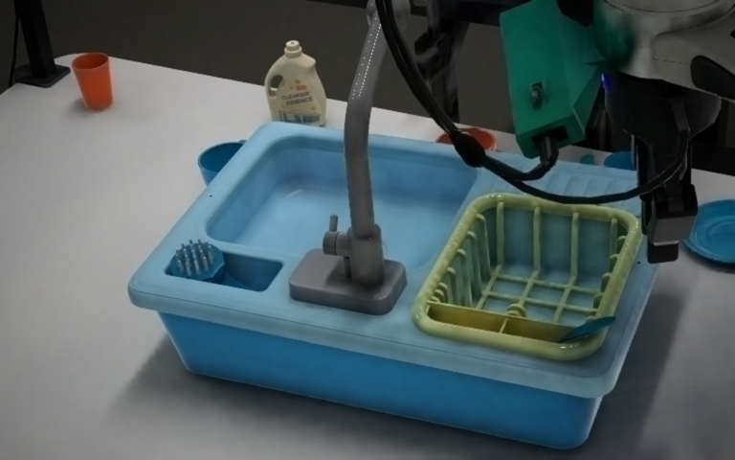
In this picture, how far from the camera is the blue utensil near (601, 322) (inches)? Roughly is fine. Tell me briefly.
37 inches, roughly.

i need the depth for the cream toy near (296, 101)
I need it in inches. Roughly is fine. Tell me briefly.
Looks like 55 inches.

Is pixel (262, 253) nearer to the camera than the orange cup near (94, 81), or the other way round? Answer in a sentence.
Pixel (262, 253) is closer to the camera.

